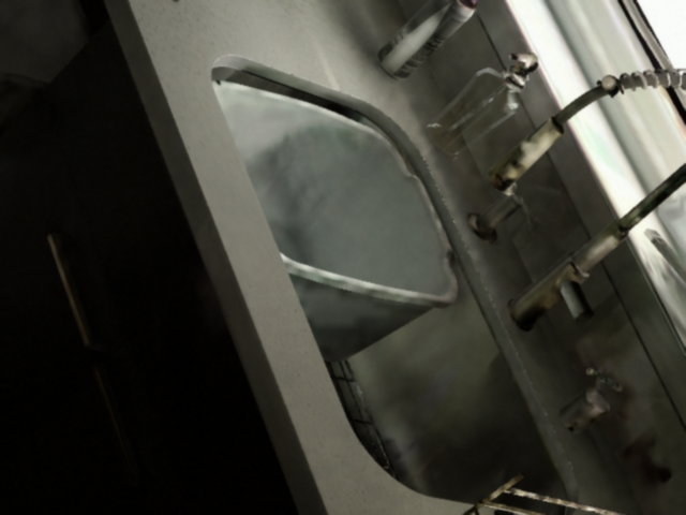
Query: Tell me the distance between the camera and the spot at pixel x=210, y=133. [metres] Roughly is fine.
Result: 2.8 m
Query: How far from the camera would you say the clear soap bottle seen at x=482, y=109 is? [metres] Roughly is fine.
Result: 3.1 m
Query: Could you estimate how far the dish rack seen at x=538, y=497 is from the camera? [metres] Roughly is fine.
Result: 2.5 m
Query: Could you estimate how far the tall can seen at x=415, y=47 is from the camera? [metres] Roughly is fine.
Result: 3.2 m
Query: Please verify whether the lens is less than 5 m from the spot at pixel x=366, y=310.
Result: yep
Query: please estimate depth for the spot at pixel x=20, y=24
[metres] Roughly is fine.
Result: 3.3 m
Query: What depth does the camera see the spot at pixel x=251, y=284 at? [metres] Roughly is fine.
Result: 2.6 m
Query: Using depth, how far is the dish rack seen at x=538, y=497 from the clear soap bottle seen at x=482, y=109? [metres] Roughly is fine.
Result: 0.8 m
